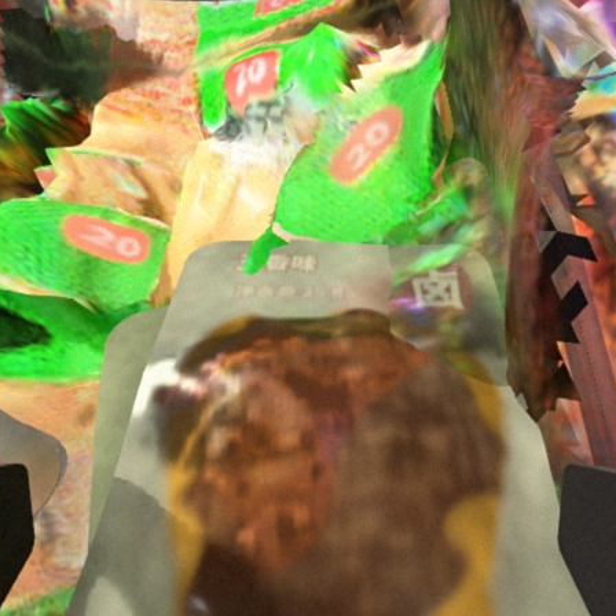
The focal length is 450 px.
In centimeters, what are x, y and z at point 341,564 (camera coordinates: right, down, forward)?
(0.5, 3.7, 6.5)

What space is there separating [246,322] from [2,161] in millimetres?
138

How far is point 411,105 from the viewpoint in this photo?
0.108 m

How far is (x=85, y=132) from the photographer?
0.607 feet

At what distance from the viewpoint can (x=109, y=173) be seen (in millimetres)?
159

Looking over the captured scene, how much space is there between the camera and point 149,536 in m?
0.071

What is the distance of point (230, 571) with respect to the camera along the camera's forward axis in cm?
6.5

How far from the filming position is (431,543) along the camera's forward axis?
2.63 inches

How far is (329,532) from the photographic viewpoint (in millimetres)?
68

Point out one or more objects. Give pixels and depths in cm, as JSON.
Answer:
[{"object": "loose green packet", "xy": [345, 168], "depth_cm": 12.5}]

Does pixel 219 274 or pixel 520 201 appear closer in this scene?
pixel 520 201

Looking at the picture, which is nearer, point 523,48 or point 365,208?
point 523,48

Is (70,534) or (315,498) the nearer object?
(315,498)

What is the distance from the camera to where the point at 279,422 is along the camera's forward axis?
0.080 meters

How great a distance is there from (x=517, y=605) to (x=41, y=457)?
0.300 feet

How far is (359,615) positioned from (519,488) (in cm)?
3.4

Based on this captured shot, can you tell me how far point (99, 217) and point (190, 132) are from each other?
0.049 m

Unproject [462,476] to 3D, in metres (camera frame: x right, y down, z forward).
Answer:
(0.026, 0.028, 0.074)
